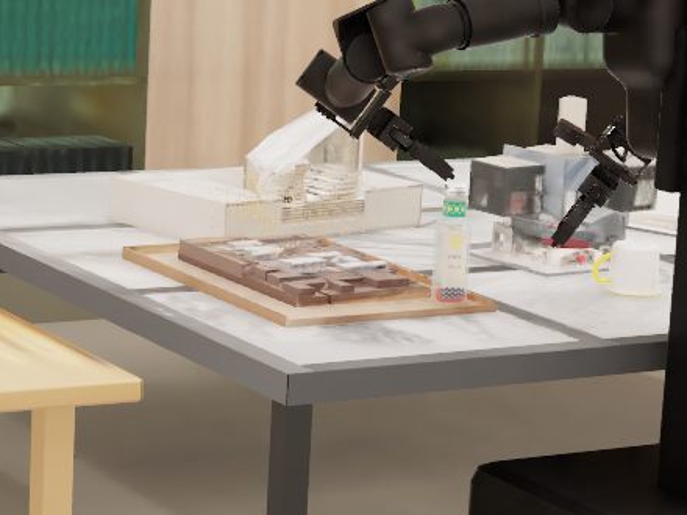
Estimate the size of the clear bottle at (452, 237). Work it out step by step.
Real size ≈ 18.5 cm
Edges: (449, 302), (454, 196)
Apparent size = sqrt((454 - 449)^2 + (302 - 196)^2) = 106 px
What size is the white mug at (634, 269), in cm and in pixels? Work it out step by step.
Real size ≈ 11.9 cm
Edges: (593, 269), (658, 269)
Apparent size = 658 - 593 = 65 px
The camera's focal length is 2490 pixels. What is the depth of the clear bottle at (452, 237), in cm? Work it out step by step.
Distance = focal length * real size / apparent size = 2490 * 18.5 / 106 = 434.6 cm
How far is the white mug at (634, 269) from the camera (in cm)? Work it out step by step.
Distance = focal length * real size / apparent size = 2490 * 11.9 / 65 = 455.9 cm
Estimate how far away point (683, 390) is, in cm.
407.6
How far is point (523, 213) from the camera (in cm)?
476.0
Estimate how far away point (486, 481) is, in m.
4.212
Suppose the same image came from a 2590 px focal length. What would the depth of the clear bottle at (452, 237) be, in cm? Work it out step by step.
Distance = focal length * real size / apparent size = 2590 * 18.5 / 106 = 452.0 cm
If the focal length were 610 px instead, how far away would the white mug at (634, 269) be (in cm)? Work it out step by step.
Distance = focal length * real size / apparent size = 610 * 11.9 / 65 = 111.7 cm
